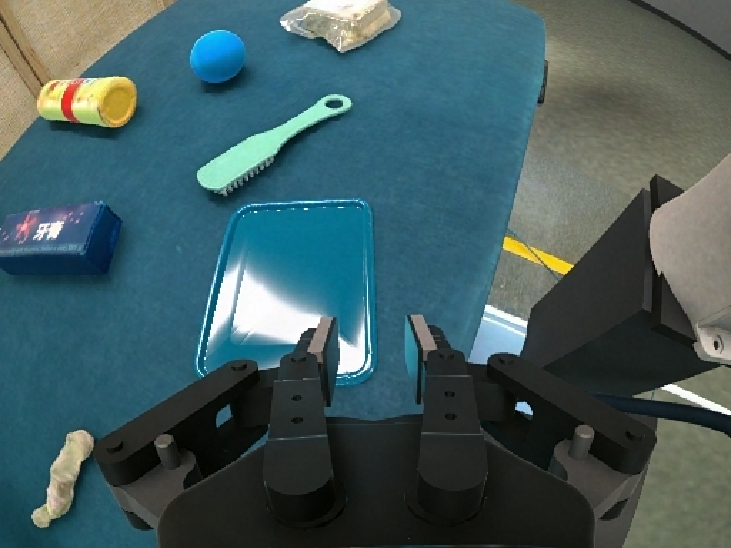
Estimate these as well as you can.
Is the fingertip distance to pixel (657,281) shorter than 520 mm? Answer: Yes
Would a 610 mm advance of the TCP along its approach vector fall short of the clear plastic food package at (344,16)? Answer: No
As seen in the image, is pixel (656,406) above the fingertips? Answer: No
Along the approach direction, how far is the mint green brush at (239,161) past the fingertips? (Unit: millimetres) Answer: 153 mm
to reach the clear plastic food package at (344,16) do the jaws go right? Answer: No
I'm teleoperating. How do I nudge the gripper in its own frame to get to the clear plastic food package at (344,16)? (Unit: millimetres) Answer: Left by 29 mm, up by 275 mm and forward by 281 mm
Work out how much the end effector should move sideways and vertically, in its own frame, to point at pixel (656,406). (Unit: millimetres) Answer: Right by 270 mm and down by 117 mm
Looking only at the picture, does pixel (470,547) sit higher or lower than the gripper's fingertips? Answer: Lower
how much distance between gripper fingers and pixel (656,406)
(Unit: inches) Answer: 12.0 in
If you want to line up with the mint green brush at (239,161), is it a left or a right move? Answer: Left
